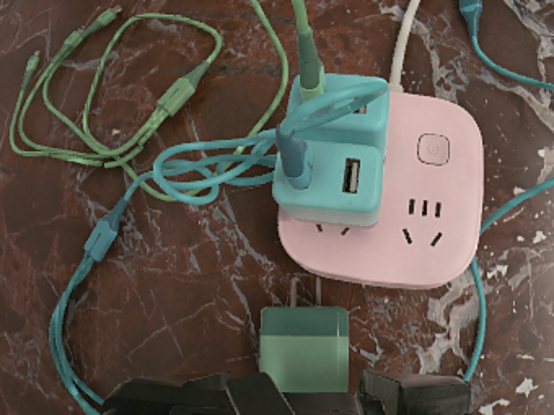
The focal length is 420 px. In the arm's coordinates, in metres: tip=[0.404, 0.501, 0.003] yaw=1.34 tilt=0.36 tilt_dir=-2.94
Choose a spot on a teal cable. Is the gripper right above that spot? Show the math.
Teal cable: pixel (473, 4)
Where the gripper would land: (303, 377)
Offset right in the picture ≈ 0.114 m
Offset up in the picture ≈ 0.222 m
Picture right, in the arm's axes = (cos(yaw), sin(yaw)) = (cos(1.34), sin(1.34)) = (0.229, 0.973)
Picture up, in the arm's axes = (-sin(yaw), cos(yaw)) = (-0.973, 0.229)
Move = offset right × picture right + offset up × picture up = 0.114 × (0.229, 0.973) + 0.222 × (-0.973, 0.229) = (-0.190, 0.162) m
Goal = tip + move = (0.404, 0.501) + (-0.190, 0.162) = (0.214, 0.663) m
Length of the move = √((-0.190)² + 0.162²) = 0.250 m
Lined up (within 0.02 m)? 0.250 ≥ 0.02, so no
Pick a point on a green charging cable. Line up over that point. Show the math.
Green charging cable: pixel (165, 104)
Where the gripper would land: (303, 377)
Offset right in the picture ≈ -0.087 m
Offset up in the picture ≈ 0.158 m
Picture right, in the arm's axes = (cos(yaw), sin(yaw)) = (cos(1.34), sin(1.34)) = (0.229, 0.973)
Picture up, in the arm's axes = (-sin(yaw), cos(yaw)) = (-0.973, 0.229)
Move = offset right × picture right + offset up × picture up = -0.087 × (0.229, 0.973) + 0.158 × (-0.973, 0.229) = (-0.174, -0.048) m
Goal = tip + move = (0.404, 0.501) + (-0.174, -0.048) = (0.230, 0.453) m
Length of the move = √((-0.174)² + (-0.048)²) = 0.180 m
Lined up to begin with (within 0.02 m)? 0.180 ≥ 0.02, so no
